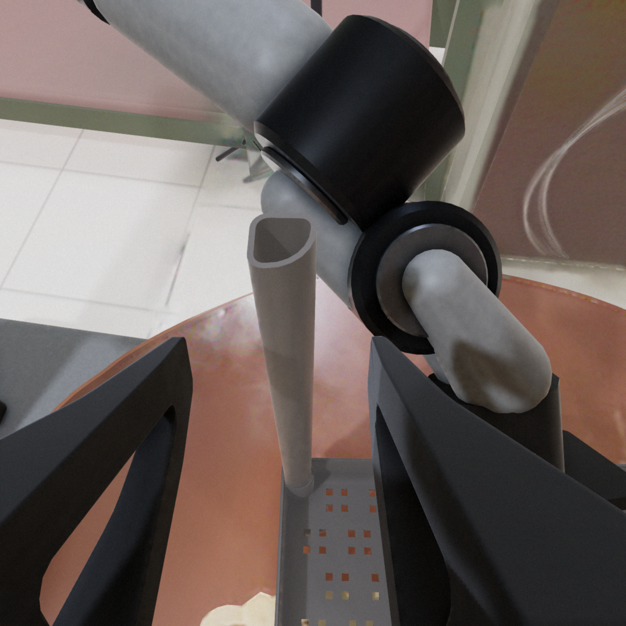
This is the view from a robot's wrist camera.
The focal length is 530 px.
The leg pole near (269, 265) is at a depth of 10.2 cm.
Pixel (94, 407) and pixel (243, 30) differ in depth, and the closer of them is pixel (94, 407).
Pixel (416, 145) has a depth from the camera of 18.6 cm.
The distance between the lens and pixel (288, 29) is 19.8 cm.
Pixel (409, 381) has a depth from the camera of 8.5 cm.
